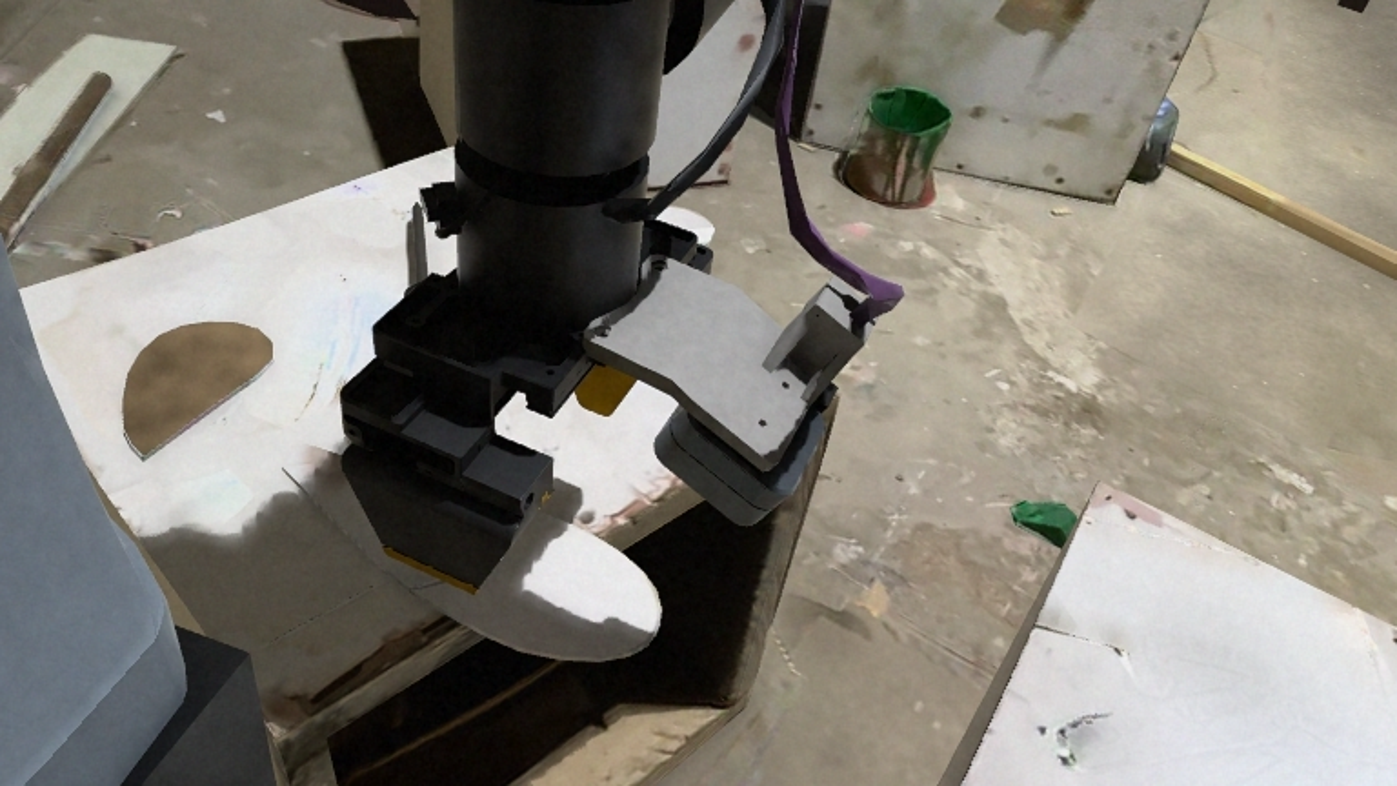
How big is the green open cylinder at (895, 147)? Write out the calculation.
True size: about 15.0 cm
Opposite edges: (874, 201), (919, 91)
Apparent size = sqrt((919 - 874)^2 + (201 - 91)^2) = 119 px
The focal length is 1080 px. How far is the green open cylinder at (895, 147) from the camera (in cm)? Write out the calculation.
Distance = focal length * true size / apparent size = 1080 * 15.0 / 119 = 136.1 cm
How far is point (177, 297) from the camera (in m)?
0.558
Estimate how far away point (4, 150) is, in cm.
115.8
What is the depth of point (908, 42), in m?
1.278
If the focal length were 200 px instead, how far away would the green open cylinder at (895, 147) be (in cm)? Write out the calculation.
Distance = focal length * true size / apparent size = 200 * 15.0 / 119 = 25.2 cm
